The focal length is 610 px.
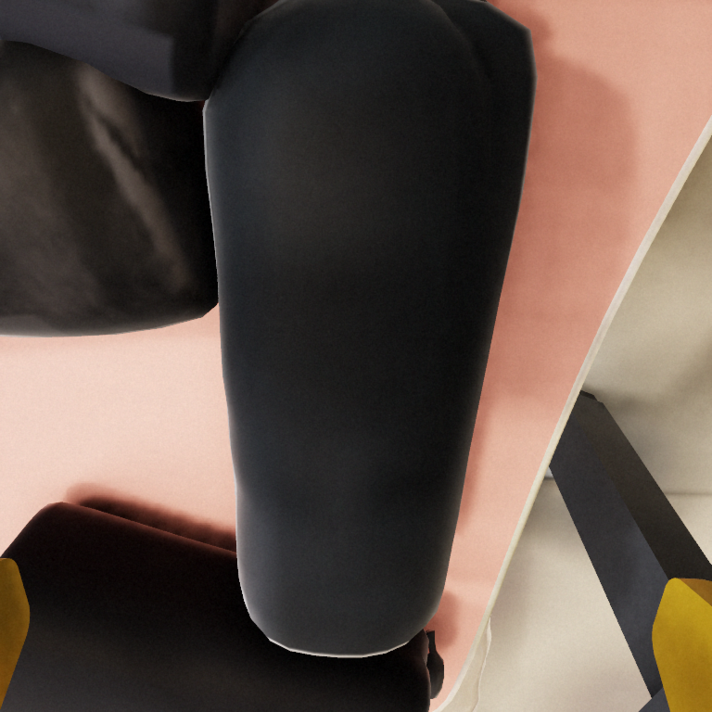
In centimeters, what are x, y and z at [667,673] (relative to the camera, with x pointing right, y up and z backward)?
(4.6, -4.7, -9.0)

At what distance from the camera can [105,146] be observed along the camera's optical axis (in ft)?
0.381

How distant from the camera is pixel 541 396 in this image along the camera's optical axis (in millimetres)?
200

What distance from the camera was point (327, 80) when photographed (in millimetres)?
109

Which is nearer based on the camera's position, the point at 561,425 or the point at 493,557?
the point at 561,425

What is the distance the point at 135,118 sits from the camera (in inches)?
4.62

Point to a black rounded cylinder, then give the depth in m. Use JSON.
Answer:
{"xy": [341, 404], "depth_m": 0.137}

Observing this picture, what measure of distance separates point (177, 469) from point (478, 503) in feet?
0.356

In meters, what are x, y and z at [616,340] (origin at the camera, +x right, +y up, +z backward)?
(0.204, 0.012, -0.477)

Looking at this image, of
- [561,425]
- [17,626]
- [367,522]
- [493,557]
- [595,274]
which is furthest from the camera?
[493,557]

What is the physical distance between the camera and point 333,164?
114mm

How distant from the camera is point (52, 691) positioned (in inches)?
7.23

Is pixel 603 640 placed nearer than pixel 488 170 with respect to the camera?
No

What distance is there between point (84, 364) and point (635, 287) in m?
0.399

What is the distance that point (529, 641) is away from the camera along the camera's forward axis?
641mm

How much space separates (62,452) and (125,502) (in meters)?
0.029

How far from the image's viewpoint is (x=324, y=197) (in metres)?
0.116

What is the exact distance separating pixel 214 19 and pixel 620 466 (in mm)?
378
